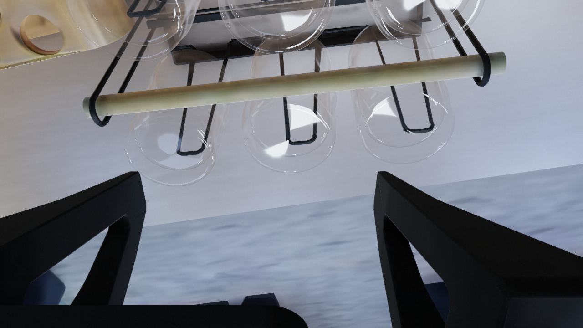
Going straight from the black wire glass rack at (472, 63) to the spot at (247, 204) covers 39 centimeters.
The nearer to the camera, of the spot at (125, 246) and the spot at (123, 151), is the spot at (125, 246).
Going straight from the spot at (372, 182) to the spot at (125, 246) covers 46 centimeters.
